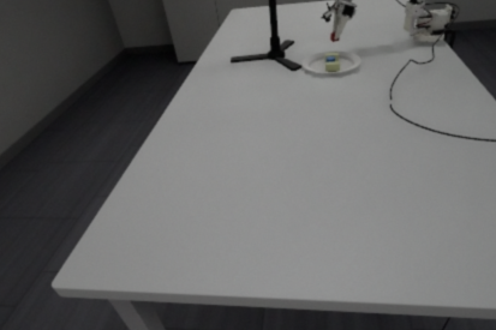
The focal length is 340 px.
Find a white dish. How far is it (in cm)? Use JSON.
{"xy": [352, 60], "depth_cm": 102.0}
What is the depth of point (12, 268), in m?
1.536
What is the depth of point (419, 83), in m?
0.876
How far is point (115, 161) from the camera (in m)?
2.109
